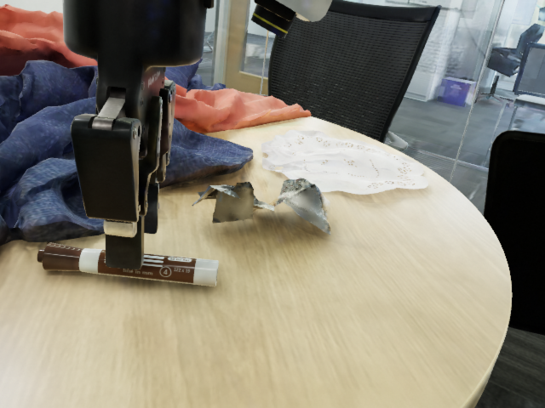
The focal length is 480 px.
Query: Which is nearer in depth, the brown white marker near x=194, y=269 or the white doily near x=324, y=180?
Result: The brown white marker
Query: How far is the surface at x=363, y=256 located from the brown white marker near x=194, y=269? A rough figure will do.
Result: About 0.15 m
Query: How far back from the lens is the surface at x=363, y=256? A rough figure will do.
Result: About 0.41 m
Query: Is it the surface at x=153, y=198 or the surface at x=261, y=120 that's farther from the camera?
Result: The surface at x=261, y=120
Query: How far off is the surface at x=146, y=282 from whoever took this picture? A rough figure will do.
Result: About 0.33 m
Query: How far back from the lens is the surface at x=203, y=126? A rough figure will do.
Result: About 0.66 m
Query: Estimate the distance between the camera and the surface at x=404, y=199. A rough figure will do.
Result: About 0.54 m
